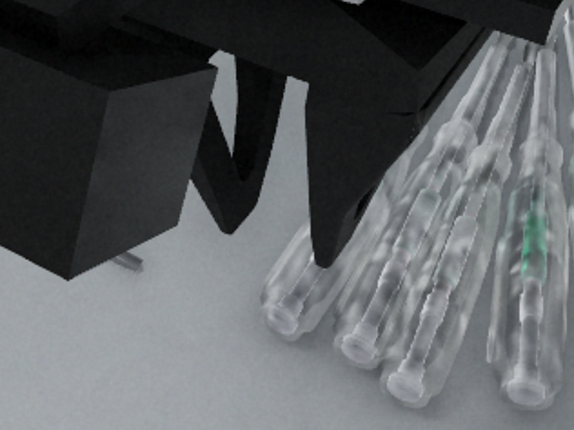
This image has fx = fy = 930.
camera range to the spot at pixel <111, 4>: 10.6 cm.
far object the spot at pixel <73, 11> vs the spot at pixel <255, 75>: The spot at pixel <255, 75>.
the spot at pixel <155, 120> distance to camera: 10.3 cm.
